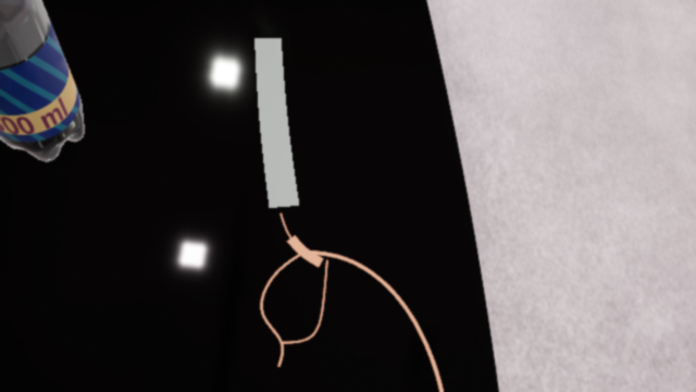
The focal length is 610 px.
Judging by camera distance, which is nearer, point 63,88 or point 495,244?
point 63,88

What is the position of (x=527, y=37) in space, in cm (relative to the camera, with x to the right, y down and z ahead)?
(32.8, -28.8, 111.6)

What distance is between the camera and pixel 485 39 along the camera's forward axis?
1097mm

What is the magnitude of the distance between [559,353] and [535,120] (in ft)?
1.280

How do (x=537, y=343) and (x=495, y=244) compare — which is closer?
(x=537, y=343)

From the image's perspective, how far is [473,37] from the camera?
109.5cm

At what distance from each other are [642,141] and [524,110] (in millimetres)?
212

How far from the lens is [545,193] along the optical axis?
38.43 inches

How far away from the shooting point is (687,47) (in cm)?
117.2

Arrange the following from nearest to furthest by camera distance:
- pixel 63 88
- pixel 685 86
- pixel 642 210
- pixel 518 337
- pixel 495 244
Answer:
pixel 63 88 < pixel 518 337 < pixel 495 244 < pixel 642 210 < pixel 685 86

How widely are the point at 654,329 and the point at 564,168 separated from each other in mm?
279

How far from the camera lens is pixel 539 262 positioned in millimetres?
921

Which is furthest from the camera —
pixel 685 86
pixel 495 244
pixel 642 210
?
pixel 685 86

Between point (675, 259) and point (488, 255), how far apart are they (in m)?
0.309

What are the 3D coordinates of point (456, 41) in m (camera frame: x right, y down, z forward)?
(0.191, -0.272, 1.084)

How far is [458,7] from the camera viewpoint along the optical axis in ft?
3.679

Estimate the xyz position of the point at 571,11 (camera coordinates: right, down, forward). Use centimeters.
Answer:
(42.4, -35.0, 116.4)

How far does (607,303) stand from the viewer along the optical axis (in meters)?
0.910

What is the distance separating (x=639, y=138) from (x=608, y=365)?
0.409 m

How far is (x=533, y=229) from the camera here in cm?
94.4

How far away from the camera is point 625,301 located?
36.07 inches

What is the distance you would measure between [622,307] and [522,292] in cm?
15.6

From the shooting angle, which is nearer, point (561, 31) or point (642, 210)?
point (642, 210)
